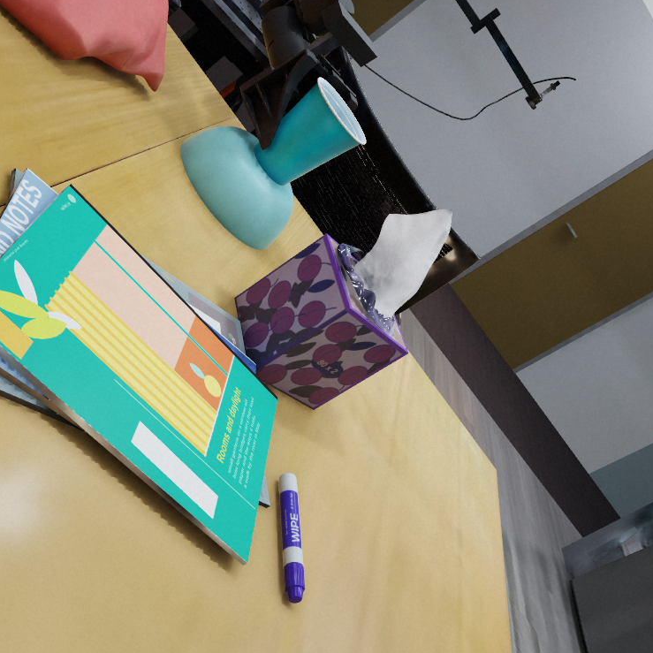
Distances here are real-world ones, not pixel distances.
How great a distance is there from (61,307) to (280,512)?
265mm

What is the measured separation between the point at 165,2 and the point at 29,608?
0.701 metres

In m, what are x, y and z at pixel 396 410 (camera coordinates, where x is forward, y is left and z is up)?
(1.054, -0.100, -0.120)

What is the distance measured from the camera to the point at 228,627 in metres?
0.526

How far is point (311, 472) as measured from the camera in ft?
2.461

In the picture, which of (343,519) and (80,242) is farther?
(343,519)

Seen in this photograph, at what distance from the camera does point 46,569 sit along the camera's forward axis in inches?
16.78

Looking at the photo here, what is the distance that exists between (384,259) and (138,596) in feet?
1.350

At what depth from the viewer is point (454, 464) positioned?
1.142m

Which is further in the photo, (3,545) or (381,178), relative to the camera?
(381,178)

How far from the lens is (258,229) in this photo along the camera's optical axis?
2.990 ft

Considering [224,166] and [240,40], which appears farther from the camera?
[240,40]

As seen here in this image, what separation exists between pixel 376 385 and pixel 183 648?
1.963 ft

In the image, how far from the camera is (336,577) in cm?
68.2

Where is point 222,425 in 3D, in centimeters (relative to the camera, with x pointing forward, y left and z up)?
(62.3, 8.8, -8.4)

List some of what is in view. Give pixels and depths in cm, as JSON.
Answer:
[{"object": "green yellow booklet", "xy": [155, 389], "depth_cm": 57.4}, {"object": "purple tissue box", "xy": [336, 331], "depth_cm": 72.8}, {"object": "teal bowl", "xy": [257, 196], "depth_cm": 89.0}, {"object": "purple marker cap", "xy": [297, 577], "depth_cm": 60.2}, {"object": "teal cup", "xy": [298, 143], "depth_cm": 88.0}]

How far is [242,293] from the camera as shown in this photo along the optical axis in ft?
2.651

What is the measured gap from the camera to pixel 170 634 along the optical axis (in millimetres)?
479
